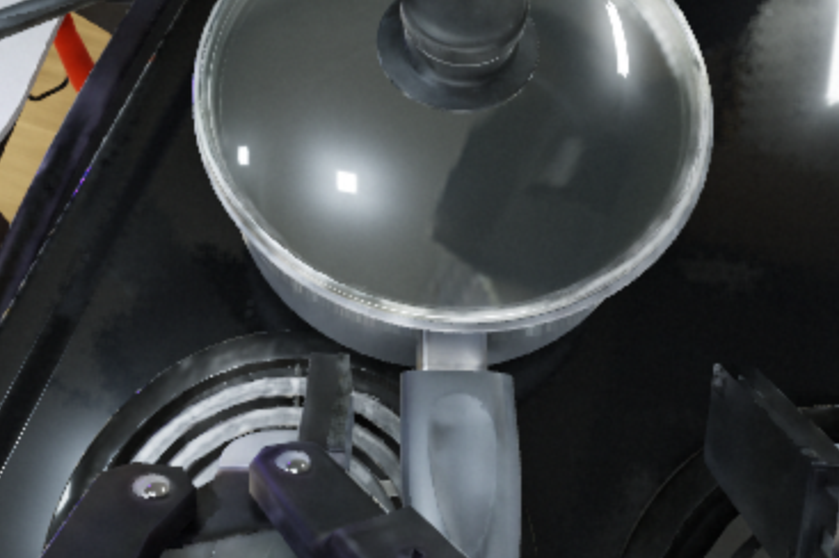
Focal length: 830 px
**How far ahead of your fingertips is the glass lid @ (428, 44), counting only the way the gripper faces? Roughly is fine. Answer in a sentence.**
Along the tool axis, the glass lid @ (428, 44) sits beyond the tool tip by 11 cm.

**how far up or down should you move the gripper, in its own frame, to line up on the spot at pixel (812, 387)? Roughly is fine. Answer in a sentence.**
The up/down offset of the spot at pixel (812, 387) from the tool axis, in the end effector's frame, is 8 cm down.

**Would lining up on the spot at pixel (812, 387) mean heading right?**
yes

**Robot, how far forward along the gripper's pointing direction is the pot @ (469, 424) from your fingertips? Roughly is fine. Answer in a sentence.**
Along where the gripper points, the separation between its tips and the pot @ (469, 424) is 8 cm.

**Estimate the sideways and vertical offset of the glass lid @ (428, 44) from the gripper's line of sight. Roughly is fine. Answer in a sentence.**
The end effector points straight at the glass lid @ (428, 44) after shifting 1 cm to the left and 6 cm up.

